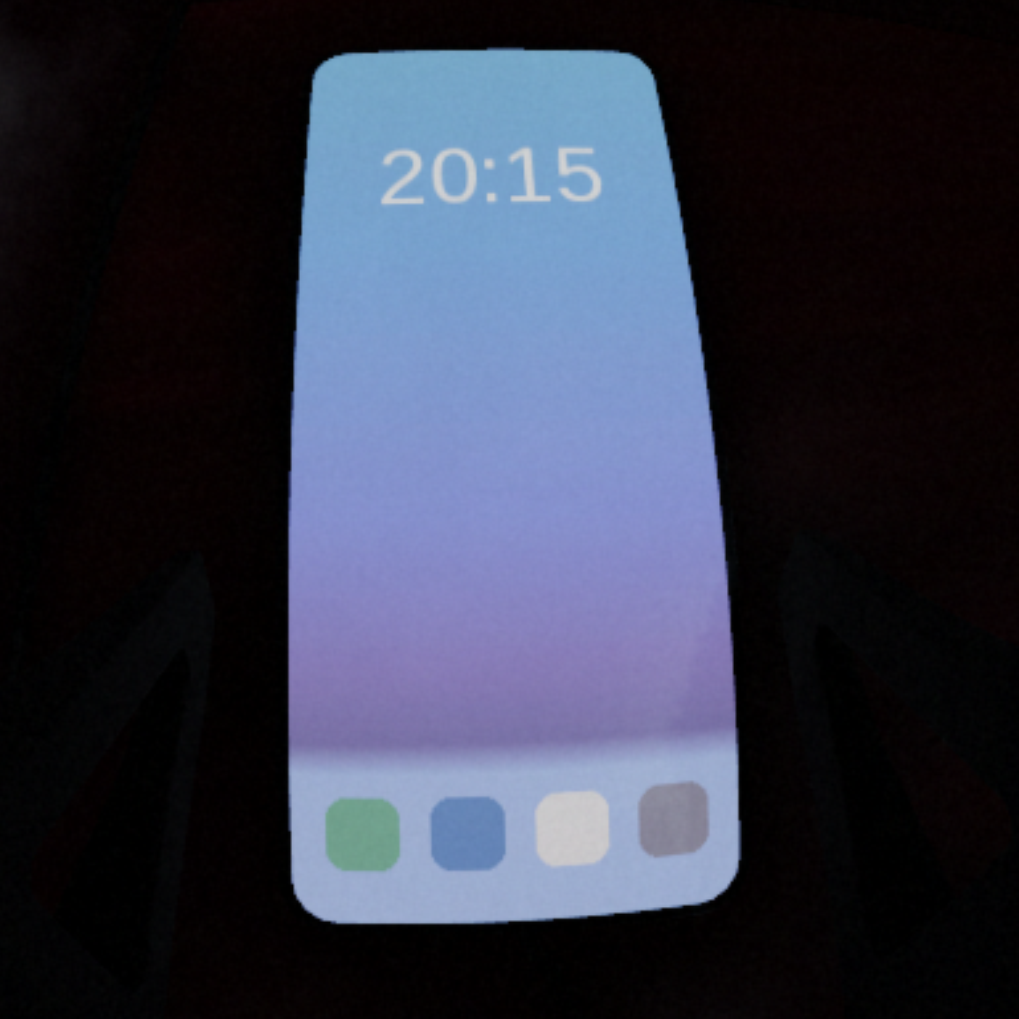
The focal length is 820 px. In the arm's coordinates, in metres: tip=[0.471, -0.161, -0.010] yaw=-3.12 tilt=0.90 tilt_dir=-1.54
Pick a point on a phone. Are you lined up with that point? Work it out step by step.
Phone: at (575, 578)
Spot straight below the gripper: (498, 582)
Error right in the image ≈ 0.012 m
Error up in the image ≈ 0.001 m
Image right, in the arm's axes = (cos(yaw), sin(yaw)) = (cos(-3.12), sin(-3.12)) = (-1.000, -0.022)
Image up, in the arm's axes = (-sin(yaw), cos(yaw)) = (0.022, -1.000)
Move = error right * image right + error up * image up = 0.012 * (-1.000, -0.022) + 0.001 * (0.022, -1.000) = (-0.012, -0.001) m
Target = tip + move = (0.471, -0.161) + (-0.012, -0.001) = (0.459, -0.162) m
Distance to move = sqrt((-0.012)^2 + (-0.001)^2) = 0.012 m
Lined up (within 0.02 m)? 0.012 < 0.02, so yes
